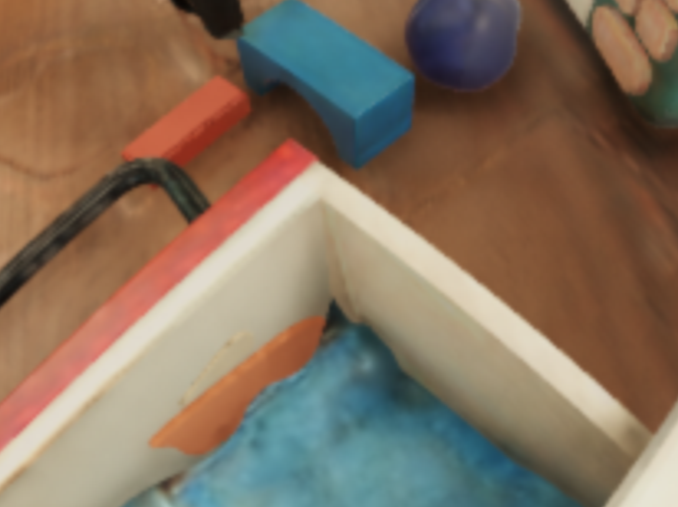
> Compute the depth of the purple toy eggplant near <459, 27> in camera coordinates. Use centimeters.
23.4cm
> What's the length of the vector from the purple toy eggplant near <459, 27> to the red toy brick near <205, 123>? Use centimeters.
9.4cm
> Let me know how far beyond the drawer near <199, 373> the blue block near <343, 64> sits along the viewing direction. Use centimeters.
8.7cm
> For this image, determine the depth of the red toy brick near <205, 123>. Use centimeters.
25.0cm
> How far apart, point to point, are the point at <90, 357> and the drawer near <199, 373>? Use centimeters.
2.8cm
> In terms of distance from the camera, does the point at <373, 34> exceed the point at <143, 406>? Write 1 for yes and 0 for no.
1
